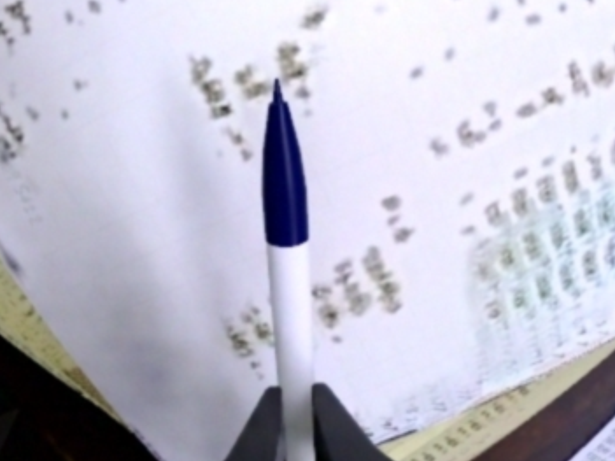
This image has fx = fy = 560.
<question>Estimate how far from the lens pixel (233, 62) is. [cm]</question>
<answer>12.5 cm</answer>
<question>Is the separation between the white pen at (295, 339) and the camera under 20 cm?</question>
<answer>yes</answer>
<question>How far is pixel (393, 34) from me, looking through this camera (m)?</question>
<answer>0.125 m</answer>
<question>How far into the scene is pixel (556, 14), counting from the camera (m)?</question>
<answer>0.125 m</answer>
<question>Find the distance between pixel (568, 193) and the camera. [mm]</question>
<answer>146 mm</answer>
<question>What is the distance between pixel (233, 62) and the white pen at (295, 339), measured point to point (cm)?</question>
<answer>6.5 cm</answer>
